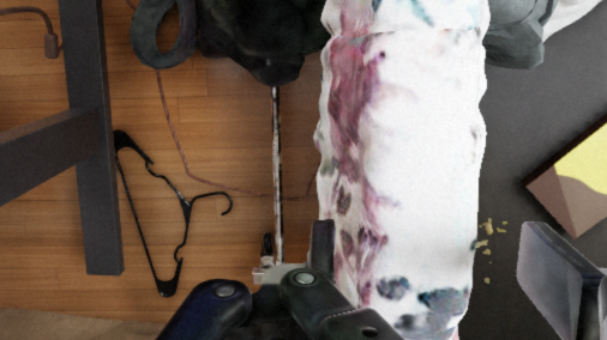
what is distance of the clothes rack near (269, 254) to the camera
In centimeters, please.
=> 105.2 cm.
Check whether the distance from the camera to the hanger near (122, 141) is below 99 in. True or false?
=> True.
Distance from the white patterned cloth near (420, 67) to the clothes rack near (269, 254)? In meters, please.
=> 0.935 m.
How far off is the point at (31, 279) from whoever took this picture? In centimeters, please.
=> 118.9 cm.
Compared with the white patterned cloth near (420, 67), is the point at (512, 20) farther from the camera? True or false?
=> True.
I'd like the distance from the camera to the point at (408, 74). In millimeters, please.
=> 148 mm.
